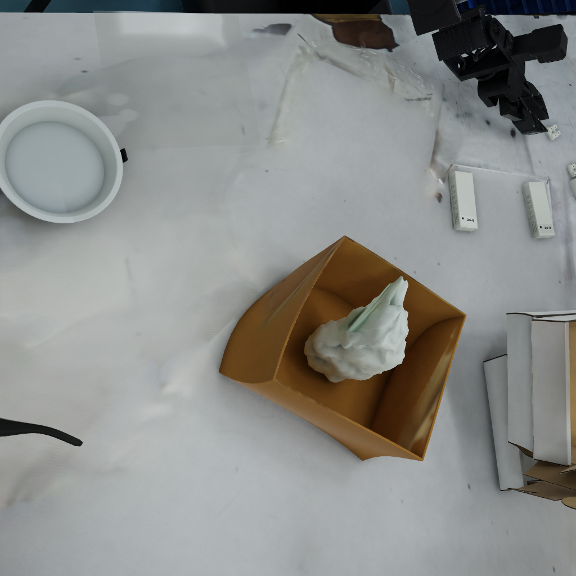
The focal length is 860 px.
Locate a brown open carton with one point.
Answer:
(354, 323)

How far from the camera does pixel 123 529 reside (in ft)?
3.50

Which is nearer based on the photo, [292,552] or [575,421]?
[292,552]

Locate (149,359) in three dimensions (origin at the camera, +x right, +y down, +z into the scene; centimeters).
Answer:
(-18.2, 9.3, 112.8)

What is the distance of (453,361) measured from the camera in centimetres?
134.1

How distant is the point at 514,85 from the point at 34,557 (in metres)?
0.98

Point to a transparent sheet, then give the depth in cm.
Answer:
(149, 100), 119.8 cm

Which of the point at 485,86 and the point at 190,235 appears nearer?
the point at 190,235

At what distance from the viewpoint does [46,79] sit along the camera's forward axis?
1151 mm

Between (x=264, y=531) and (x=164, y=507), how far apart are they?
0.14 m

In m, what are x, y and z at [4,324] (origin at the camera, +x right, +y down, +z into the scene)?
(-0.348, 0.045, 1.058)

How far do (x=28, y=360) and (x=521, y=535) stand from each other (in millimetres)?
785

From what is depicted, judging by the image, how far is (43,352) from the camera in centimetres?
107.1

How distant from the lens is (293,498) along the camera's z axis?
1175mm

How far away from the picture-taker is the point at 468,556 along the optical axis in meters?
1.28

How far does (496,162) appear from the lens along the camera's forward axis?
147.2 centimetres

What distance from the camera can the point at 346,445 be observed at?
3.993 feet

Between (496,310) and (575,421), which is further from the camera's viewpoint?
(496,310)

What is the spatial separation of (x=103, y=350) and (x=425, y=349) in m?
0.44

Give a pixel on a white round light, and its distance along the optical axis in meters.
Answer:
(47, 178), 1.087 meters
